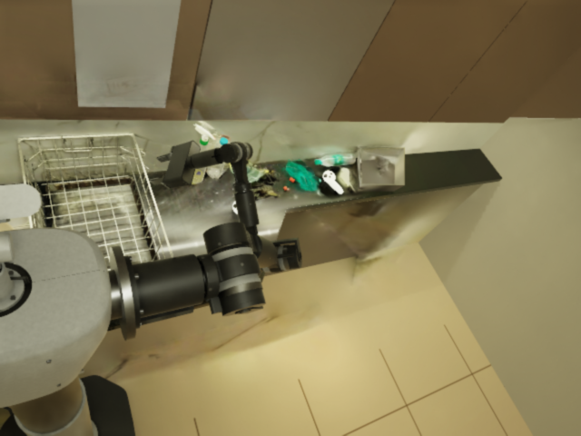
[request] Determine whether the grey rectangular container at [371, 163] is positioned at a distance of less than 540 centimeters from the camera.
[reply] yes
[request] Report the depth value at the green net at [307, 174]. (in centimetres) Just the number.
[reply] 197.0
[request] What's the spatial distance between the grey rectangular container at [371, 163] and point [192, 44] (centimetres)? Just the number.
[reply] 145.3
[request] What's the z-distance of point [63, 86] from the camera (centimetres)? Just the number.
[reply] 89.1
[request] What's the z-distance of point [414, 116] from the camera (centimetres)? Just the number.
[reply] 146.7
[request] How far away from the viewer does point [270, 261] sit (centimetres)? Just the number.
[reply] 110.4
[request] Tell me by how much point [192, 44] is farther from the camera than point [118, 298]. (in centimetres) Just the number.
[reply] 19.2
